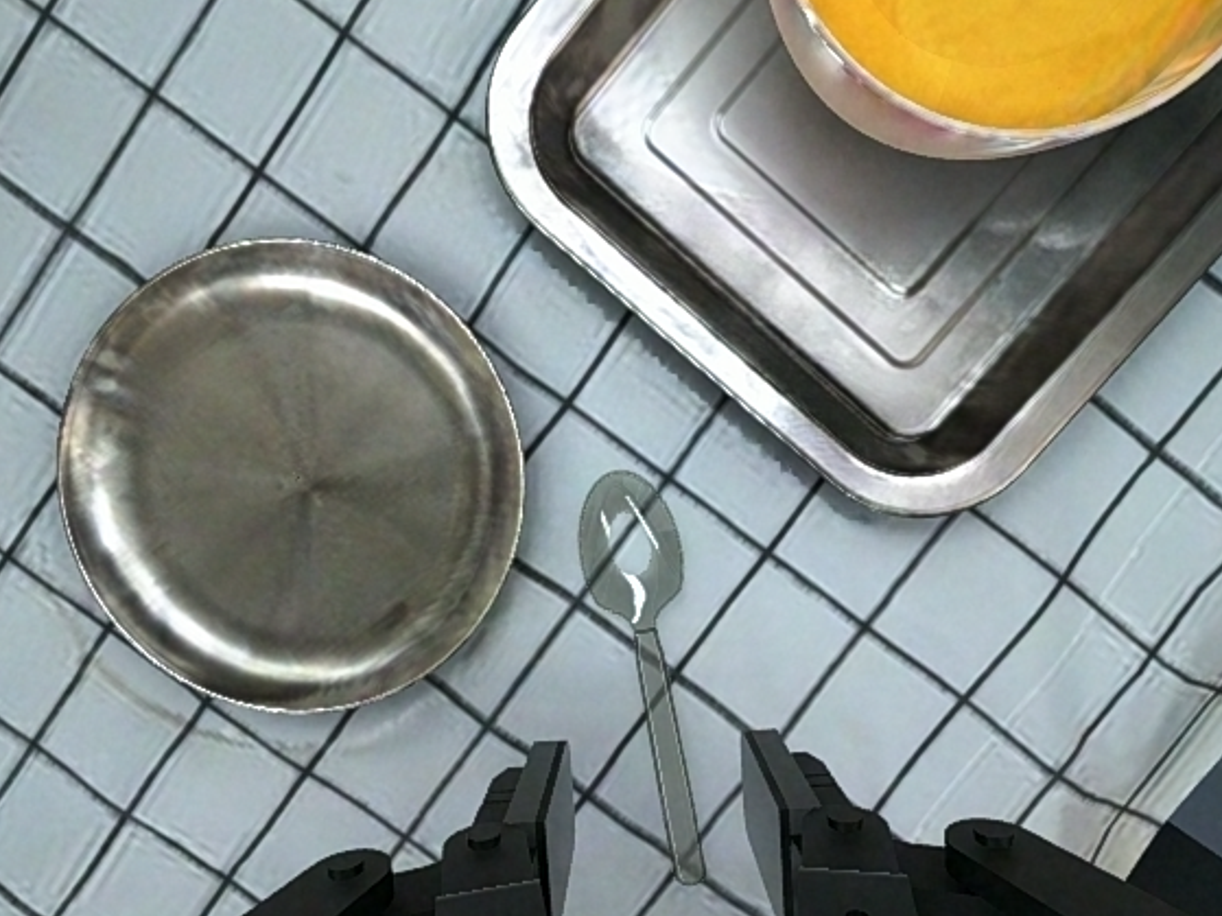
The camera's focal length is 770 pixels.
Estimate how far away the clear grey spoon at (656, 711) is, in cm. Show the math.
Physical span ≈ 13.4 cm
Opposite edges: (616, 470), (685, 885)
Span in pixels = √((685 − 616)² + (885 − 470)²) = 421 px
Depth = focal length × physical span / span in pixels = 770 × 13.4 / 421 = 24.5 cm
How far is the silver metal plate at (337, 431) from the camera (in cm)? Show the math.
Physical span ≈ 14.1 cm
Opposite edges: (290, 236), (290, 714)
Span in pixels = 714 − 236 = 478 px
Depth = focal length × physical span / span in pixels = 770 × 14.1 / 478 = 22.7 cm
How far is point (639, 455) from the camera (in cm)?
23.5
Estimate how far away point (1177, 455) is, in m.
0.231
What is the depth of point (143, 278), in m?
0.233
